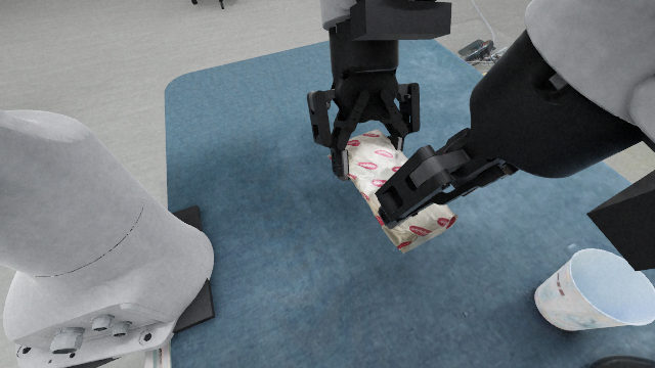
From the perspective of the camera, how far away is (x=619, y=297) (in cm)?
28.7

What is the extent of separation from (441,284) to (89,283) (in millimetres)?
371

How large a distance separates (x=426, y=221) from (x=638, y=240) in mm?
187

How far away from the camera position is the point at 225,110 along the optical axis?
57.8cm

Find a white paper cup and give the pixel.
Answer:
(600, 277)

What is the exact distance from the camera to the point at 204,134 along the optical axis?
53.5 centimetres

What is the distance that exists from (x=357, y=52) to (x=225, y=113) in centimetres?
38.5

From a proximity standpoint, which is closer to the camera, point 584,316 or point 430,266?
point 584,316

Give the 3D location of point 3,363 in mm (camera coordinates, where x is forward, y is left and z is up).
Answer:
(954, 1125, -624)

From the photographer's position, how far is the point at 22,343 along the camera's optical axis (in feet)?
0.91

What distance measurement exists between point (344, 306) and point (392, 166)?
18.0 centimetres

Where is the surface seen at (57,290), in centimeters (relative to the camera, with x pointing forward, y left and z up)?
(23.9, 23.5, -9.3)

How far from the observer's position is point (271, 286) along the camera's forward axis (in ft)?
1.16

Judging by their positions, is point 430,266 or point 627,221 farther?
point 430,266

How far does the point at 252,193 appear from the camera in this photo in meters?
0.44

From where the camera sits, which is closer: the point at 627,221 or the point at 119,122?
the point at 627,221

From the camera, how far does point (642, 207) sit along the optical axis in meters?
0.10

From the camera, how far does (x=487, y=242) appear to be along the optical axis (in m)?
0.38
